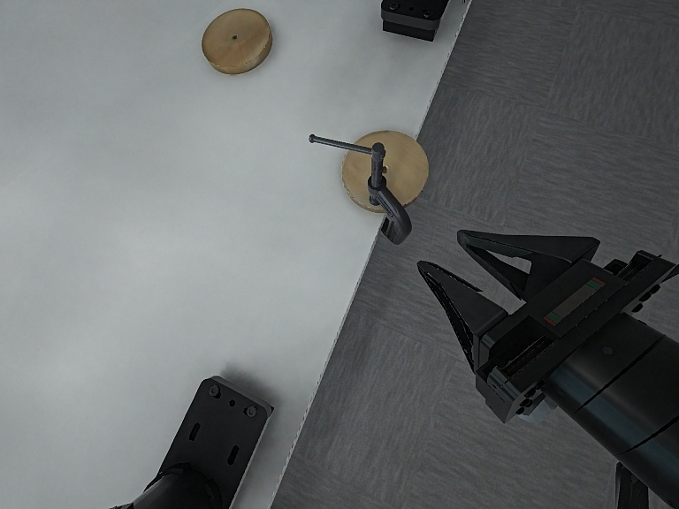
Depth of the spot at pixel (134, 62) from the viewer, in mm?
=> approximately 366 mm
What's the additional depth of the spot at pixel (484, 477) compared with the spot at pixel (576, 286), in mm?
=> approximately 697 mm
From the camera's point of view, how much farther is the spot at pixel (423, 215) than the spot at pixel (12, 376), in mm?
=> approximately 717 mm
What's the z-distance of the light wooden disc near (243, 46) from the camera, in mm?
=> approximately 335 mm
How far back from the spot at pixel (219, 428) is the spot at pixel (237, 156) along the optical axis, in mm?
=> approximately 86 mm
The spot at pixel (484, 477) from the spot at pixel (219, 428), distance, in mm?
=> approximately 976 mm
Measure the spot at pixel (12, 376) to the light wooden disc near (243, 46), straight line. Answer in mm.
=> approximately 464 mm
